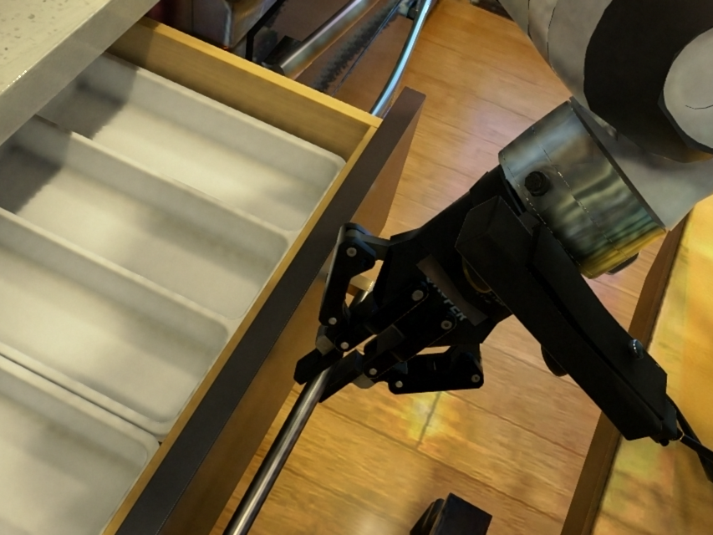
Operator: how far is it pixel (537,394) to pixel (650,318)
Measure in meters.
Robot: 1.017 m.
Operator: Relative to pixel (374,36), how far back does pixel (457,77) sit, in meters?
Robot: 0.774 m.
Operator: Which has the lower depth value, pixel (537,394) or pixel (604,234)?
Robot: Pixel (604,234).
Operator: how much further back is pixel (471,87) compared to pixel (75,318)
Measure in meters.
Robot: 1.386 m.
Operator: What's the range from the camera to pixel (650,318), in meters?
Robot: 0.497 m.
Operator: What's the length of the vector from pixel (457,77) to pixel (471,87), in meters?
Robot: 0.045 m.
